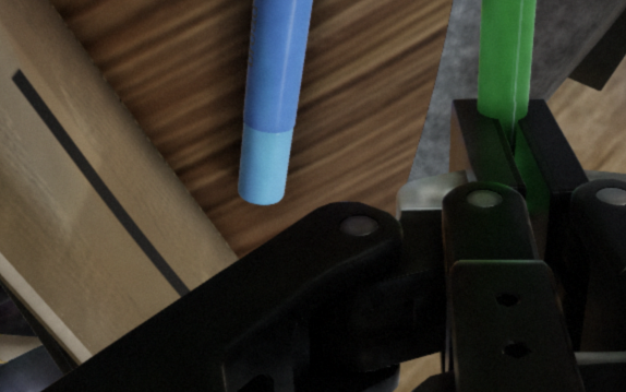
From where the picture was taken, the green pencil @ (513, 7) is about 147 mm away.
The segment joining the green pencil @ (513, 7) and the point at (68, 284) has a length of 116 mm.
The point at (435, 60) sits 273 mm from the camera.
